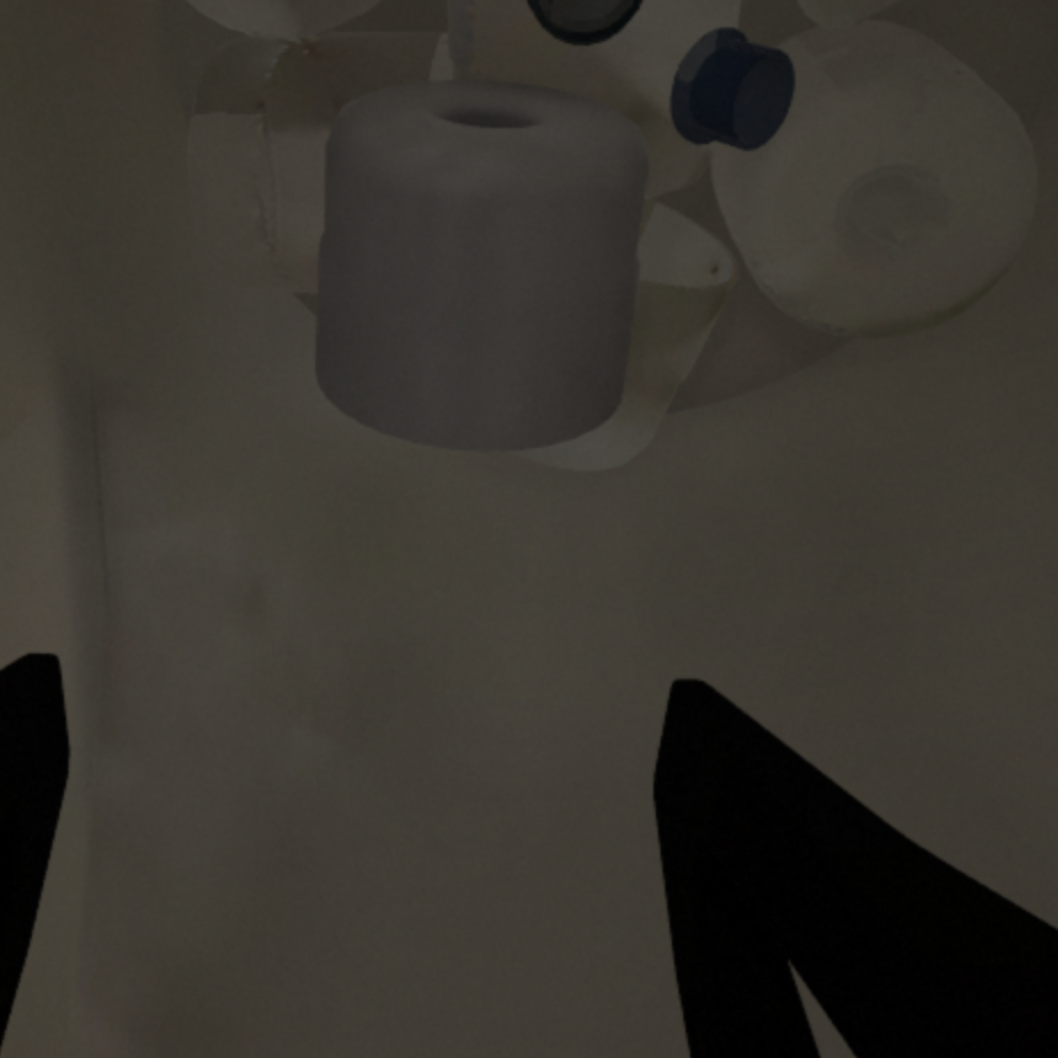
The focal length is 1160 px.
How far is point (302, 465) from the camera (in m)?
0.263
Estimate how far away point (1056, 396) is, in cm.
22.0
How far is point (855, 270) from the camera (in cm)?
23.7
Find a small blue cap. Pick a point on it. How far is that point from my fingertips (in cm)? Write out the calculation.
Where the fingertips would meet: at (365, 718), depth ~ 11.2 cm
Small blue cap: at (755, 101), depth ~ 23.2 cm
Ahead = object depth - fingertip depth = 23.2 - 11.2 = 12.0 cm
Right of the fingertips ~ 7.4 cm
Down from the fingertips ~ -9.1 cm
Straight-line distance = sqrt(ahead**2 + right**2 + down**2) = sqrt(12.0**2 + 7.4**2 + (-9.1)**2) = 16.8 cm
